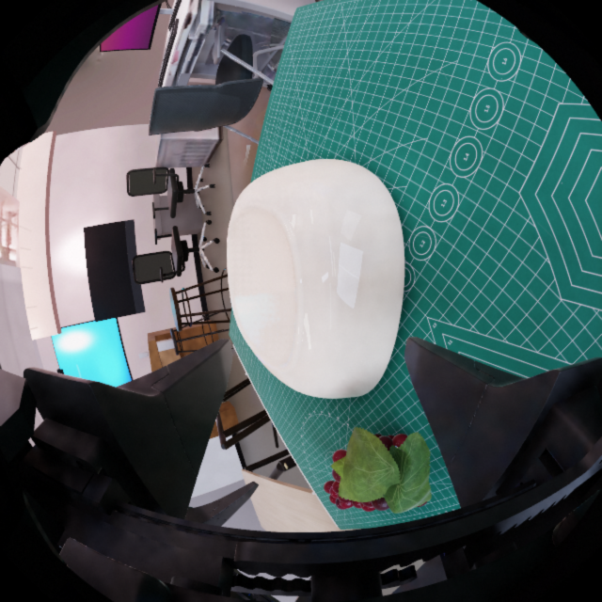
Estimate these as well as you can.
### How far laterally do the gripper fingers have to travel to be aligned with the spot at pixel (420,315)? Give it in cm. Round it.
About 7 centimeters to the right, I think.

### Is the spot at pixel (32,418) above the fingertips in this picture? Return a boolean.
False.

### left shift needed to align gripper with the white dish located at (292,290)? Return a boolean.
true

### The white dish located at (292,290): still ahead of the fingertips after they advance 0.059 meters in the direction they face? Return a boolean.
true

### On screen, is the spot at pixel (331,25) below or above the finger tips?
The spot at pixel (331,25) appears above the finger tips in the 2D image.

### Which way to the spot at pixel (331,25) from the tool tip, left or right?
Right!

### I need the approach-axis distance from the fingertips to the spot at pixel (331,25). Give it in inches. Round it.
Around 6 inches forward.

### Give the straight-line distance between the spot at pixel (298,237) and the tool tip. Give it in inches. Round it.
Around 4 inches, I'd say.

